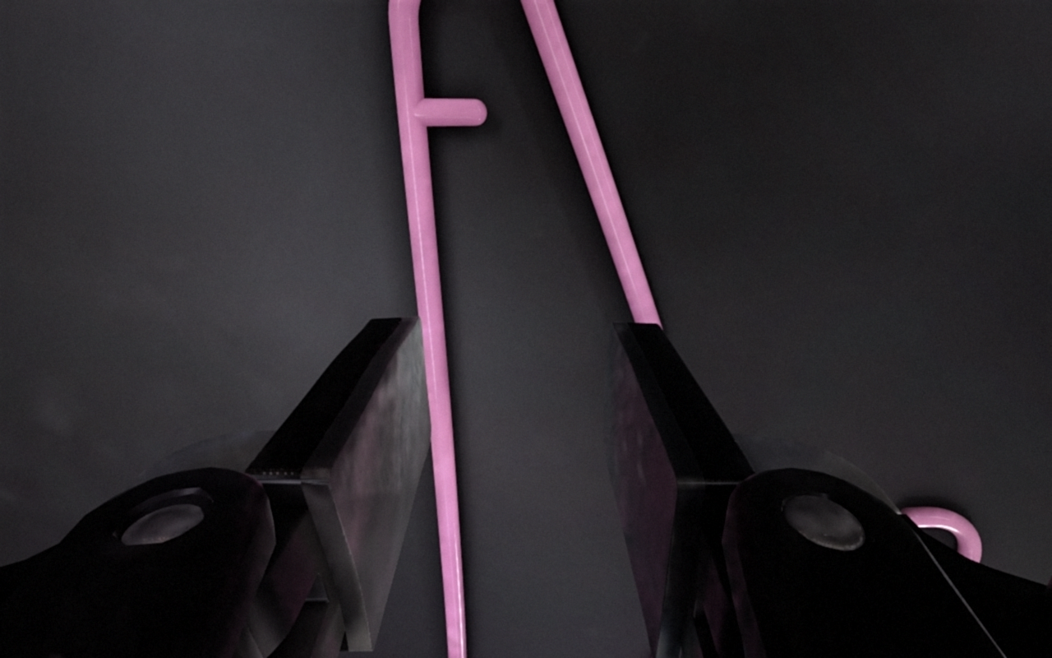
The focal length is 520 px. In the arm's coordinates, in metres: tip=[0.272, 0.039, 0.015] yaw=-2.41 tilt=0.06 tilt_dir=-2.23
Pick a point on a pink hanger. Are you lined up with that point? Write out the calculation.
Pink hanger: at (464, 112)
Going straight down, the gripper lands at: (503, 261)
Offset right in the image ≈ -0.008 m
Offset up in the image ≈ 0.038 m
Image right, in the arm's axes = (cos(yaw), sin(yaw)) = (cos(-2.41), sin(-2.41)) = (-0.744, -0.668)
Image up, in the arm's axes = (-sin(yaw), cos(yaw)) = (0.668, -0.744)
Move = offset right · image right + offset up · image up = -0.008 · (-0.744, -0.668) + 0.038 · (0.668, -0.744) = (0.031, -0.023) m
Goal = tip + move = (0.272, 0.039) + (0.031, -0.023) = (0.303, 0.016) m
Length of the move = √(0.031² + (-0.023)²) = 0.039 m
Lined up (within 0.02 m)? 0.039 ≥ 0.02, so no
